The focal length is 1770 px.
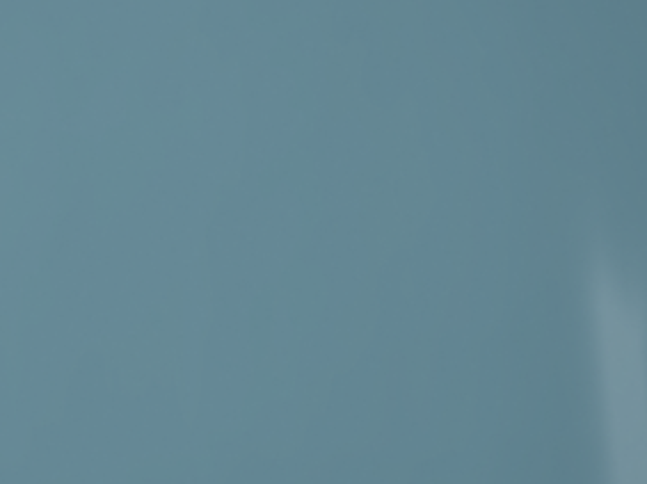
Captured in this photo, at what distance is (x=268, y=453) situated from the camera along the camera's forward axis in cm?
3.1

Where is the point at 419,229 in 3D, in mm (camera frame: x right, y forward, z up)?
(2, 33, 0)

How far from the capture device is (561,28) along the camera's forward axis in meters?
0.035

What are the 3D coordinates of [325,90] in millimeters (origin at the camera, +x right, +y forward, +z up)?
(0, 34, 3)

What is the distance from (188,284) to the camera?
32mm

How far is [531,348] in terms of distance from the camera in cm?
3.3

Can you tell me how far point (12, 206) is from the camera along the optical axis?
1.29 inches

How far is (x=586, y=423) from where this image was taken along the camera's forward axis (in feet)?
0.107

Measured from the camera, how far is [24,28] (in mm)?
34

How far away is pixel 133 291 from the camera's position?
32mm

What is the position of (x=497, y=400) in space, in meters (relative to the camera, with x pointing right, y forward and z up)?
(0.003, 0.032, -0.003)

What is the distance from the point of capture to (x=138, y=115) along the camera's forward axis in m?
0.033
